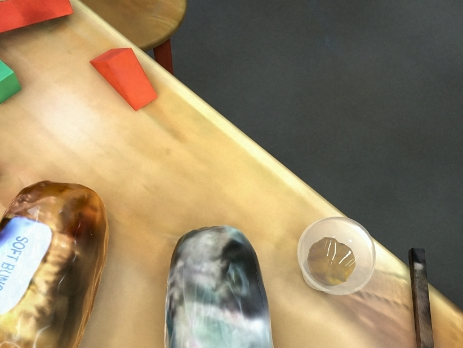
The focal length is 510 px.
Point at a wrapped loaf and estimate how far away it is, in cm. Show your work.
Pixel: (211, 266)
Edge pixels: (164, 314), (269, 312)
Apparent size = sqrt((269 - 164)**2 + (314 - 312)**2) = 105 px
True size ~ 10.4 cm
Distance from the camera = focal length * true size / apparent size = 510 * 10.4 / 105 = 50.5 cm
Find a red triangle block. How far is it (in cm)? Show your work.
Pixel: (138, 85)
Edge pixels: (108, 50), (140, 108)
Apparent size = sqrt((140 - 108)**2 + (108 - 50)**2) = 66 px
True size ~ 9.6 cm
Distance from the camera = focal length * true size / apparent size = 510 * 9.6 / 66 = 74.2 cm
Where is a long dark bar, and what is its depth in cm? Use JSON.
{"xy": [424, 339], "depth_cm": 58.9}
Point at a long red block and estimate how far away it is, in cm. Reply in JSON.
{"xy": [22, 16], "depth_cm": 67.5}
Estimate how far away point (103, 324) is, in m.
0.56
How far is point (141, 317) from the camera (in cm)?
56.9
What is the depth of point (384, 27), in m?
2.18
